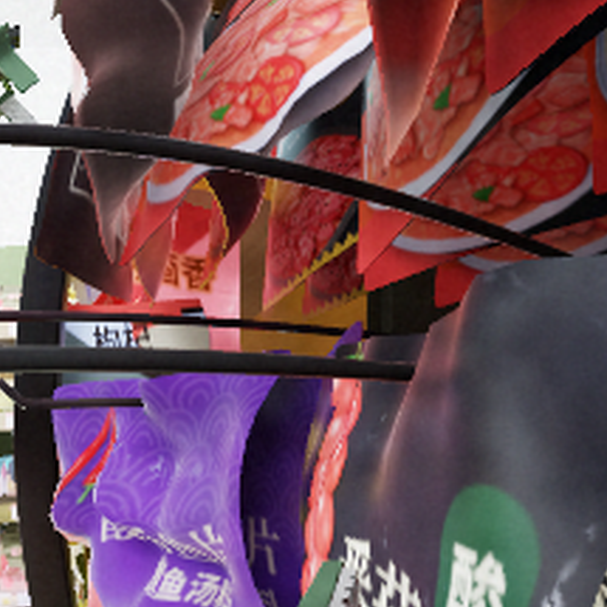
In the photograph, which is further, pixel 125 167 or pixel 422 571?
pixel 125 167

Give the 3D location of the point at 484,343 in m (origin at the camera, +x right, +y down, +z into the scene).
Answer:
(0.028, 0.006, 0.074)

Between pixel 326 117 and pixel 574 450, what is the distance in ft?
0.927

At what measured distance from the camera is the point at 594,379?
0.190ft

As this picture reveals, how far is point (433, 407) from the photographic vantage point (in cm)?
9.6

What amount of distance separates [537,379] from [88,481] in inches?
10.72

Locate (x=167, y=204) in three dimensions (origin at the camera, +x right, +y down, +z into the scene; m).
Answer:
(-0.050, -0.038, 0.181)

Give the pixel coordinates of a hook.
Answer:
(182, 151)

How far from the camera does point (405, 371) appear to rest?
12.2cm

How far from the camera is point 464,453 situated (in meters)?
0.074

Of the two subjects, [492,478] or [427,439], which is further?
[427,439]

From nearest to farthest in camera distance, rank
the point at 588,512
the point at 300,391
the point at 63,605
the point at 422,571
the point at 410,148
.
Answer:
the point at 588,512 < the point at 422,571 < the point at 410,148 < the point at 300,391 < the point at 63,605

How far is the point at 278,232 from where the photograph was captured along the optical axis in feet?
1.124

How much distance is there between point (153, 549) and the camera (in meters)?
0.238

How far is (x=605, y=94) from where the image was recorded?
134 millimetres

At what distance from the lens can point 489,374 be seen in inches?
2.79

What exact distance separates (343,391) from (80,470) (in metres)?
0.178

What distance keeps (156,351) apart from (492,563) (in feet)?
0.249
